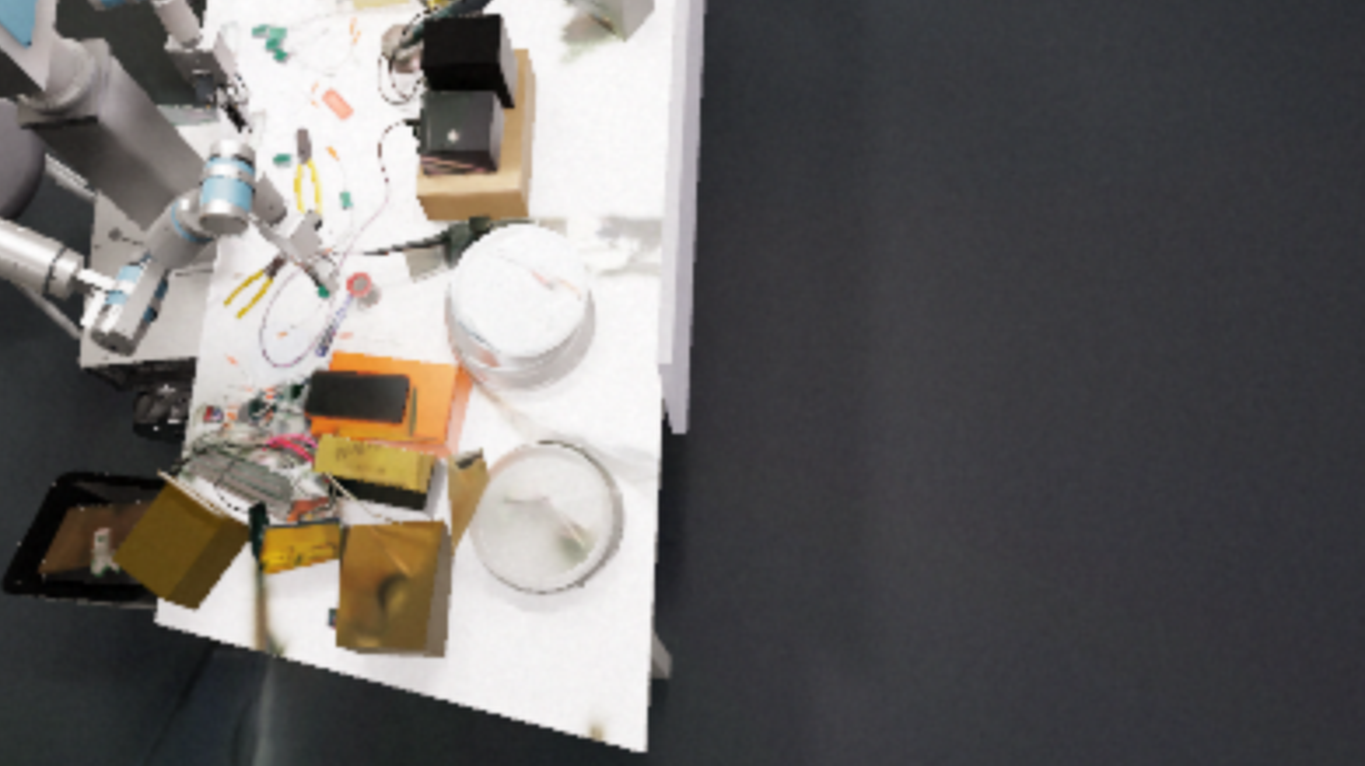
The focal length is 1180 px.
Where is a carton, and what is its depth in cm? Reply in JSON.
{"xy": [397, 620], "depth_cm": 162.7}
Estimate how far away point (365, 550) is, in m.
1.672
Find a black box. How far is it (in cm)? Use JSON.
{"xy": [456, 61], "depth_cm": 177.9}
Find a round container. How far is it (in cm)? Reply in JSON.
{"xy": [526, 281], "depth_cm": 180.6}
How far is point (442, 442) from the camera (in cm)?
174.9
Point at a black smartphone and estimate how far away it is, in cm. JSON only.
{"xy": [376, 403], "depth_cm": 178.1}
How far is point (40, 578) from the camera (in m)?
2.368
